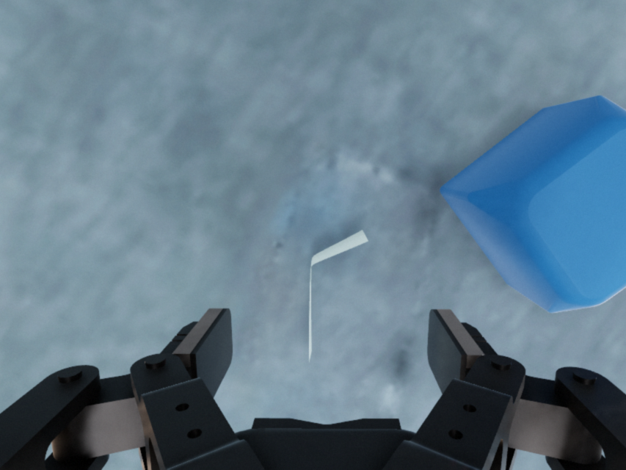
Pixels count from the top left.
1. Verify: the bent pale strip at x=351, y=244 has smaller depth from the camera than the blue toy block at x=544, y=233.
no
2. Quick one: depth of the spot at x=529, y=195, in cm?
Close to 13.1 centimetres.
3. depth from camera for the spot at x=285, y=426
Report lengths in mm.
I'd estimate 85 millimetres.
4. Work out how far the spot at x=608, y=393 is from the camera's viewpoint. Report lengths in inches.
The depth is 3.5 inches.
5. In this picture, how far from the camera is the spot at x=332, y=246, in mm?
Around 193 millimetres.
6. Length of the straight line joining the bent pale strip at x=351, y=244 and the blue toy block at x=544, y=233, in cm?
About 7.9 centimetres apart.
